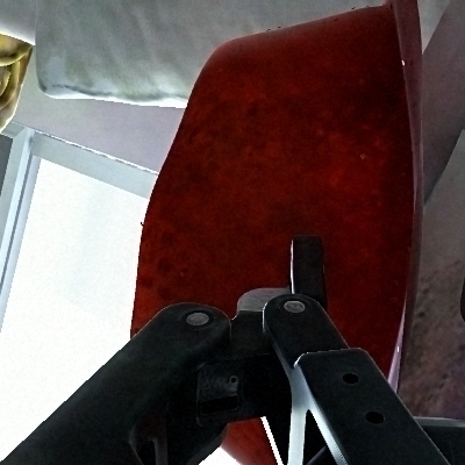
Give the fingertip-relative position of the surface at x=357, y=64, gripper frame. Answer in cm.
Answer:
The move is 0.6 centimeters to the left, 4.8 centimeters up and 4.4 centimeters forward.
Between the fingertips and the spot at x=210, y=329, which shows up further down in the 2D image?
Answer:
The spot at x=210, y=329 is further down in the 2D image.
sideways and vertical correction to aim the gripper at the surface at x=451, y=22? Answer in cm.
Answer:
3.7 centimeters to the right and 5.6 centimeters up in the gripper frame.
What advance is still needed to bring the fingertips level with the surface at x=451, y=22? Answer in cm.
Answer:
Around 10.2 centimeters to go.
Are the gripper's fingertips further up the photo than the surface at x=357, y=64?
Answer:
No.
